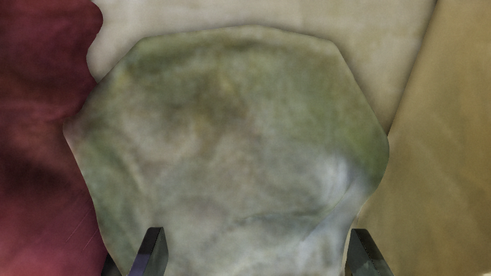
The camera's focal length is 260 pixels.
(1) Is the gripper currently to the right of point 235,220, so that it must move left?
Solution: Yes
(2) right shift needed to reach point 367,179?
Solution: Yes
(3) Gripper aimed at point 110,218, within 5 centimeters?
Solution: No
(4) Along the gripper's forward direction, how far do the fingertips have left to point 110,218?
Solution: 47 millimeters
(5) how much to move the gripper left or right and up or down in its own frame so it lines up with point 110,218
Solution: Left: 108 millimeters / down: 37 millimeters
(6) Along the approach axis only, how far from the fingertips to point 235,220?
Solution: 12 millimeters
